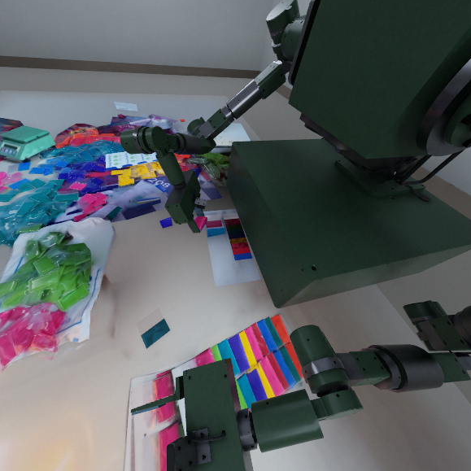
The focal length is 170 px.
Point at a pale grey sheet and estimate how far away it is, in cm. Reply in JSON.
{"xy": [224, 249], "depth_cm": 61.1}
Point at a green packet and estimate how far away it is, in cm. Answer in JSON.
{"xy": [65, 303], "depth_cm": 45.3}
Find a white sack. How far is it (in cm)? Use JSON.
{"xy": [79, 316], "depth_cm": 42.7}
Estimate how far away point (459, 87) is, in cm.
18.1
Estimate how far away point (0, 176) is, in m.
0.748
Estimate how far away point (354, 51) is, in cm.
27.9
